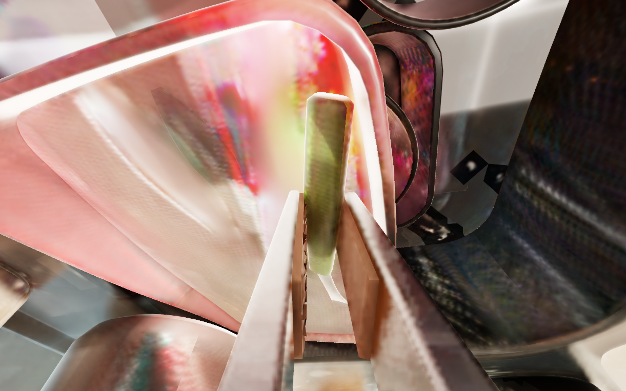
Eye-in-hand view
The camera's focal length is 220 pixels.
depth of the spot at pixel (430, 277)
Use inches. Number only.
8.7
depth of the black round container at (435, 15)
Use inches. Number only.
3.9
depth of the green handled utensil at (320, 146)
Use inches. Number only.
2.5
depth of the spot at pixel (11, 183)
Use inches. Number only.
3.1
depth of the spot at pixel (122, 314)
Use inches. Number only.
5.8
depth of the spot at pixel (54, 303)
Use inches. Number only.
5.5
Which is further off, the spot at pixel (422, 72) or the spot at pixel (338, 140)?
spot at pixel (422, 72)
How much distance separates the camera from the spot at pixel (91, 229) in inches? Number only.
4.1
